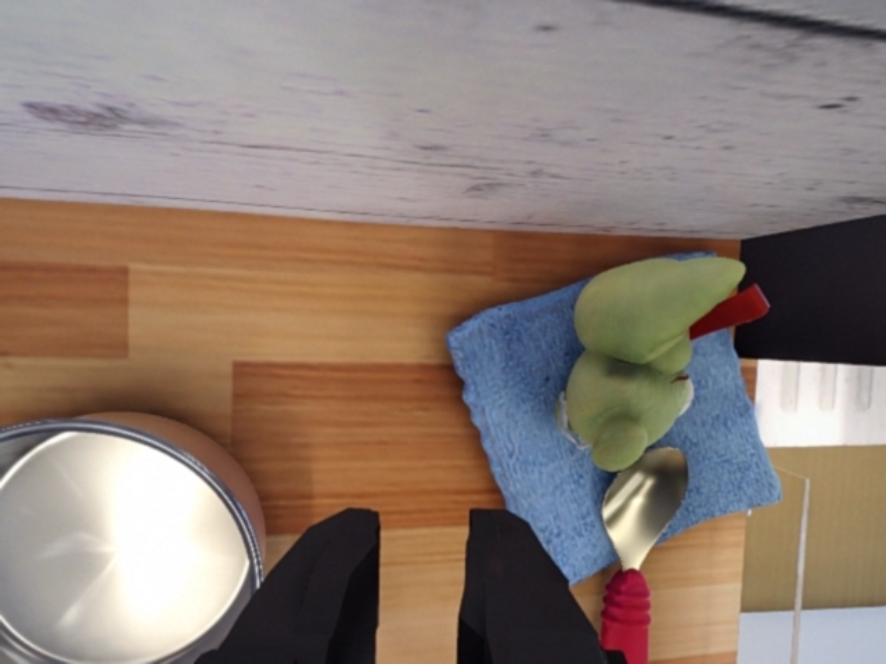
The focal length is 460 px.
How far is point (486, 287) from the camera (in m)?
0.165
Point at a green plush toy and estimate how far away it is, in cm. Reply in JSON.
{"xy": [634, 320], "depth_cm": 11.9}
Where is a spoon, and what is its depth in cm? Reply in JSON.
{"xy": [631, 529], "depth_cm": 17.0}
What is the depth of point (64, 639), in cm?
14.5
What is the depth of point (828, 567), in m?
0.321
